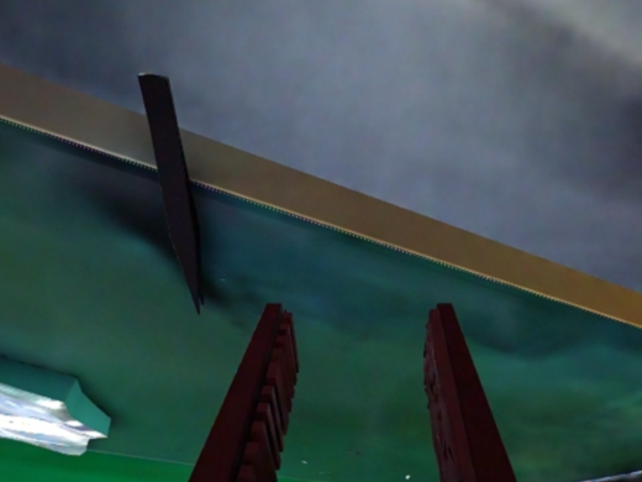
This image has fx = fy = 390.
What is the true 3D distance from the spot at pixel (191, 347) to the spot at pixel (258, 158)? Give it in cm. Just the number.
13.3
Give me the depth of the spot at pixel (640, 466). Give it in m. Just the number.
0.342
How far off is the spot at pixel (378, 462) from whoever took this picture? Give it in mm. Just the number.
375
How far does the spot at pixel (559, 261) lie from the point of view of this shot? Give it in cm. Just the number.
120.2
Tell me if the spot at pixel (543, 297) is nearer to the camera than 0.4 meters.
yes
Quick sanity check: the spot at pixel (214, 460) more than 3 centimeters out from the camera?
yes
